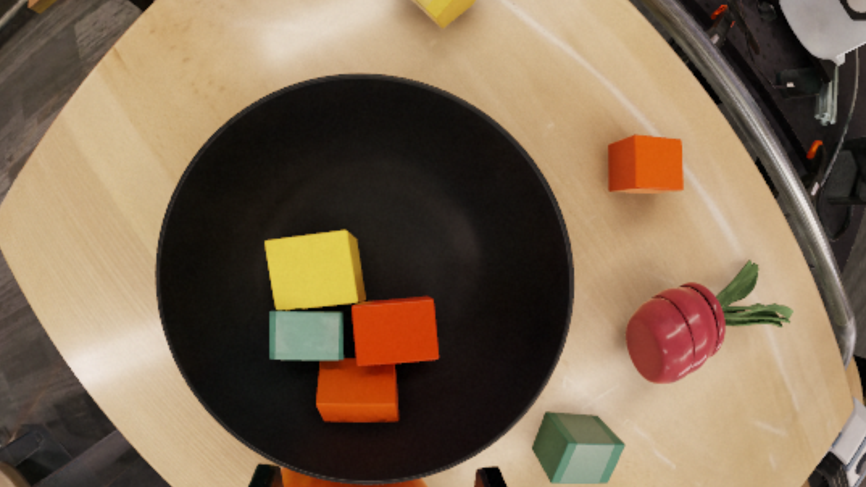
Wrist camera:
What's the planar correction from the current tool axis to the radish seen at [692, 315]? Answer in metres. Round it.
0.16 m right and 0.03 m up

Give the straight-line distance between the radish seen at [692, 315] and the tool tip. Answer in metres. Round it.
about 0.17 m

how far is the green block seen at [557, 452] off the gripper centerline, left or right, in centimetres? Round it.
9 cm right

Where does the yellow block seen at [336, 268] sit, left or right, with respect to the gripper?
left

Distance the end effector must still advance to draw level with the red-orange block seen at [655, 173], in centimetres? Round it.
about 7 cm

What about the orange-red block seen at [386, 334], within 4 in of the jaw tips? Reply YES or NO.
YES

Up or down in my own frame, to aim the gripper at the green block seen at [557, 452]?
down

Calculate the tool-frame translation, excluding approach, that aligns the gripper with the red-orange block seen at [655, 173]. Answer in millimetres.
140 mm right and 103 mm up

